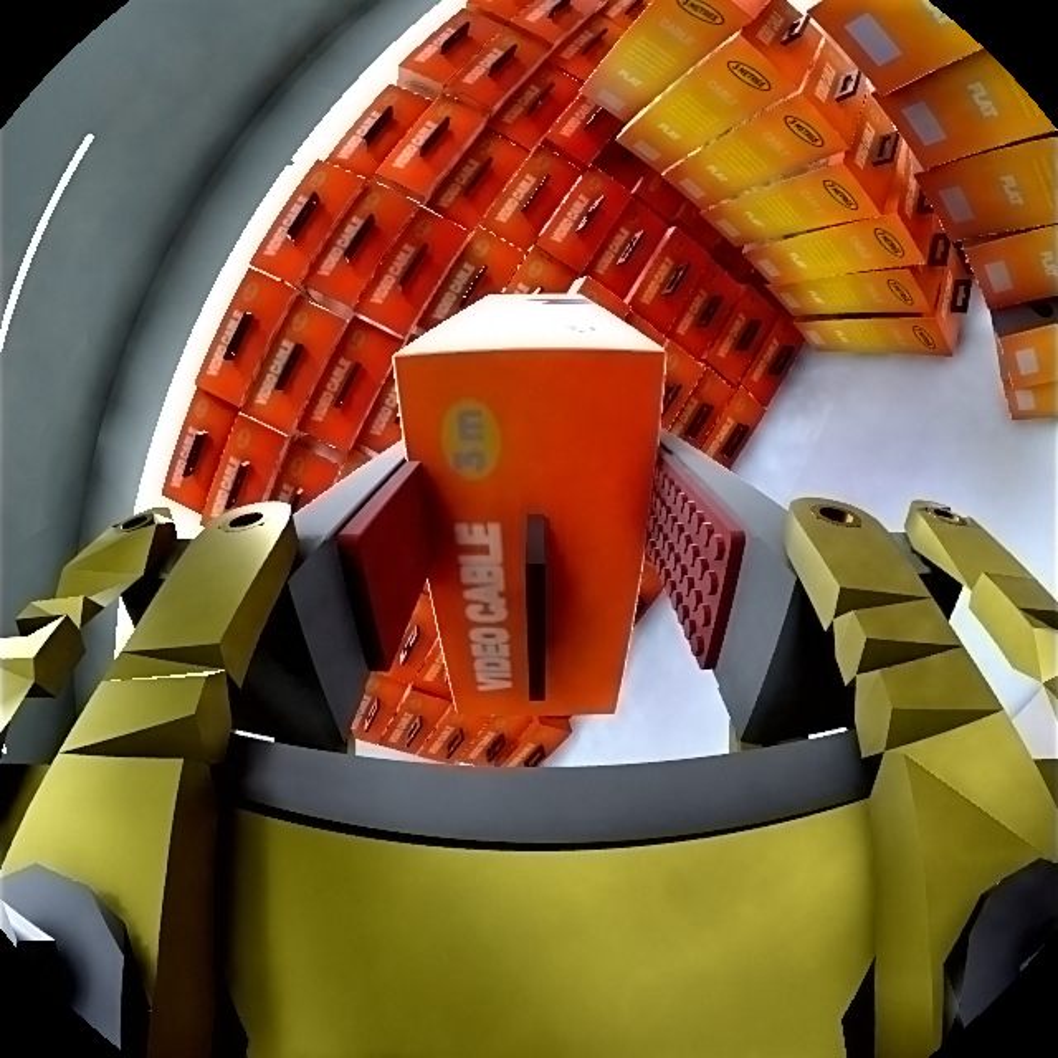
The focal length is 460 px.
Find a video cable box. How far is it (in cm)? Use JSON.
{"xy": [830, 242], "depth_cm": 23.3}
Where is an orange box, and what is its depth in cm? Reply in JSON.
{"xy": [524, 399], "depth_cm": 7.4}
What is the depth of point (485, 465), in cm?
8.1
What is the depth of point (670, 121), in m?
0.216
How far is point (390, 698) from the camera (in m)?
0.424
